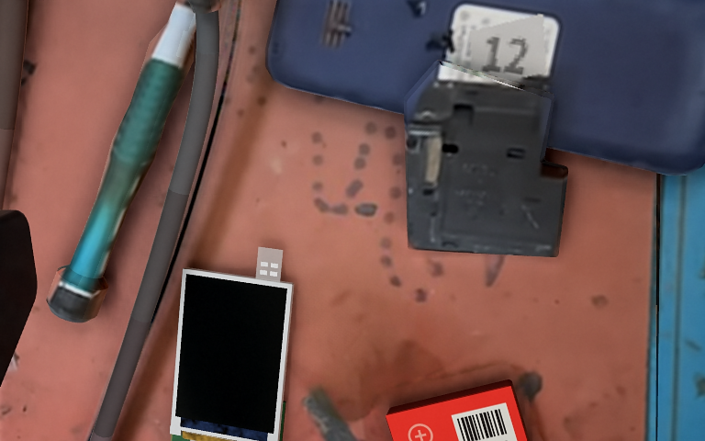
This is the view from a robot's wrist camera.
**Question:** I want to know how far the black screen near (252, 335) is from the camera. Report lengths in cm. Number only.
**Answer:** 23.1

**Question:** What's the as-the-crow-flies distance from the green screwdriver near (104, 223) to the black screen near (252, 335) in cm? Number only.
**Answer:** 5.1

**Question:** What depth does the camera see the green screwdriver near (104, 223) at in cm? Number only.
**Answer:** 22.8

